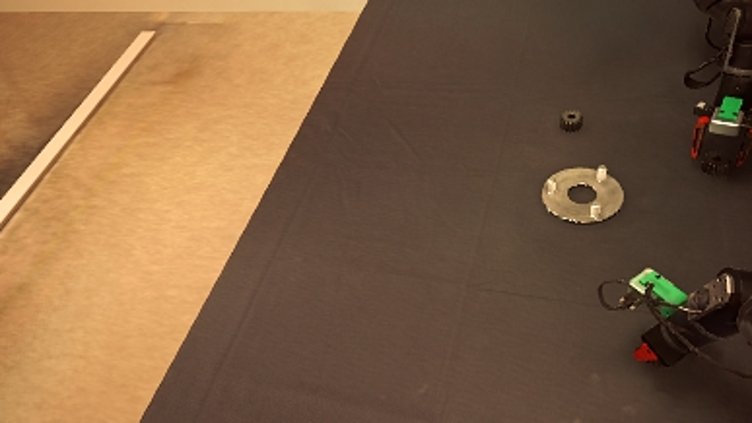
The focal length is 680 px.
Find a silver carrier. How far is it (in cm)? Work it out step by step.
Position in the image: (558, 187)
Endpoints: (542, 201), (623, 192)
Span in pixels = sqrt((623 - 542)^2 + (201 - 192)^2) = 81 px
Actual span: about 14.0 cm
Distance = focal length * actual span / span in pixels = 680 * 14.0 / 81 = 117.5 cm
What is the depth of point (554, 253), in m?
1.145
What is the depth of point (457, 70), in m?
1.574
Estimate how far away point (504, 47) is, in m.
1.605
